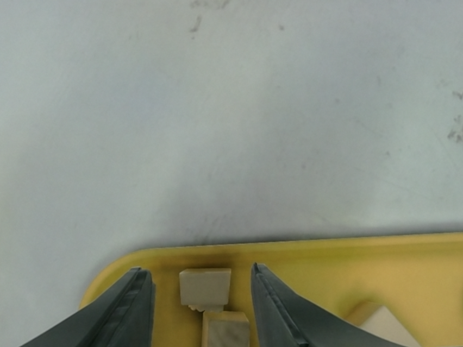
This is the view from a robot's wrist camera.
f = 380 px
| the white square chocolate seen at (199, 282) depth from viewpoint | 15.5 centimeters |
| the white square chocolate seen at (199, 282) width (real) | 2.0 centimeters |
